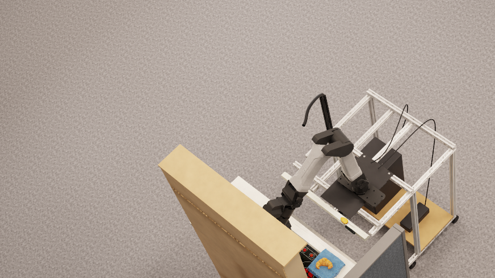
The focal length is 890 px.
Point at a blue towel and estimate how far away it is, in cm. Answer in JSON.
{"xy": [327, 273], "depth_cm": 334.0}
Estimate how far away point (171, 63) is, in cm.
479.7
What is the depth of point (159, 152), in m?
4.543
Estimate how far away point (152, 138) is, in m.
4.590
